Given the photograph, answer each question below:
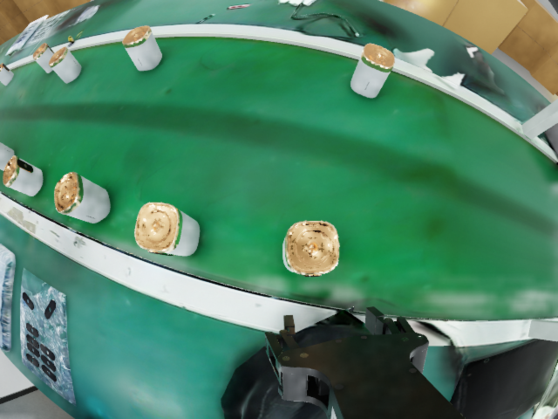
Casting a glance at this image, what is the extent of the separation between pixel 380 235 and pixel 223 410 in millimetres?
302

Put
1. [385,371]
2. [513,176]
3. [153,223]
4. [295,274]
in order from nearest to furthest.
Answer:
[385,371] → [153,223] → [295,274] → [513,176]

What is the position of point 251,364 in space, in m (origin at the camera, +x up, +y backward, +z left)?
(-0.173, -0.234, 0.031)

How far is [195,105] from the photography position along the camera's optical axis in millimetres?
337

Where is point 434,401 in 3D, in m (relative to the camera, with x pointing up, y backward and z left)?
(-0.075, -0.060, -0.061)

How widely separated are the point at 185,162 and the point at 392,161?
0.293 meters

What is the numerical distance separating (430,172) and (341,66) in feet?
0.755

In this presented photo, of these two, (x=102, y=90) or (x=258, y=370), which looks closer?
(x=258, y=370)

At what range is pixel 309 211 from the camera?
0.302m

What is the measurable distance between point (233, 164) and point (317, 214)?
0.418ft

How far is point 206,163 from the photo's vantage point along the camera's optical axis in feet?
1.030

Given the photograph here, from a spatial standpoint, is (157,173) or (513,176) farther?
(513,176)

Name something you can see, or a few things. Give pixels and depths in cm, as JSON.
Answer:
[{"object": "canister", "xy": [309, 241], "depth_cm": 21.9}, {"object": "clear plastic sheet", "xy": [57, 331], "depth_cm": 23.4}]

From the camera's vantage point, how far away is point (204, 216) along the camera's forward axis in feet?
0.976

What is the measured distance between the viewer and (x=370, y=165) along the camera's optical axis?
32.0cm

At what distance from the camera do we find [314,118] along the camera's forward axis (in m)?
0.335

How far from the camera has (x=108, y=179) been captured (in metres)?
0.306

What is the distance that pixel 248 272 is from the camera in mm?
283
